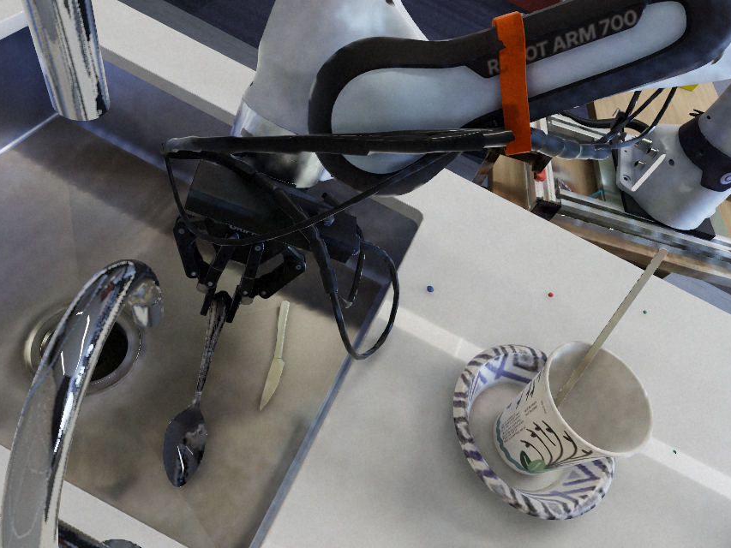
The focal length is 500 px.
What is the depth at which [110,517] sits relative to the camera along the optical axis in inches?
13.78

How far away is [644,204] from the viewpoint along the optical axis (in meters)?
0.85

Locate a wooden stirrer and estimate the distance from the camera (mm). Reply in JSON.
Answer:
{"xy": [649, 271], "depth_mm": 370}

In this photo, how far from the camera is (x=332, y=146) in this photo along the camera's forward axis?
0.28 meters

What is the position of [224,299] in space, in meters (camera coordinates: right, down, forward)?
(-0.149, 0.027, 0.531)

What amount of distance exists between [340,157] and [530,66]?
0.401ft

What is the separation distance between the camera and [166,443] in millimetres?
495

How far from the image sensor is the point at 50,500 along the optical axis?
6.76 inches

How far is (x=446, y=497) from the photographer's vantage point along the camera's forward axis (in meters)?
0.42

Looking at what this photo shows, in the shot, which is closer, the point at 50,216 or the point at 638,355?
the point at 638,355

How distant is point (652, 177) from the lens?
82.8 cm

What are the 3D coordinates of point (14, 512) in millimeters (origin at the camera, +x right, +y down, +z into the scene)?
(-116, 79, 166)

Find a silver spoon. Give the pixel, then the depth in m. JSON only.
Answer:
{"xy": [181, 447], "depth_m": 0.508}

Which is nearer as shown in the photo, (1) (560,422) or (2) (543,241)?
(1) (560,422)

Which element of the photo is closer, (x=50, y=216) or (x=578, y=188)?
(x=50, y=216)

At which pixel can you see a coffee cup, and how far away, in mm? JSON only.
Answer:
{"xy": [560, 437], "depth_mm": 365}

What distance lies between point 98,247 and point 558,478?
59.1 centimetres

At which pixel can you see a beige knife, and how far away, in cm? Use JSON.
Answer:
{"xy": [273, 372], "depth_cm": 60.1}

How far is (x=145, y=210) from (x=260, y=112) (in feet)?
1.18

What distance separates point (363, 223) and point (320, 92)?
34.1 cm

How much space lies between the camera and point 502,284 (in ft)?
1.84
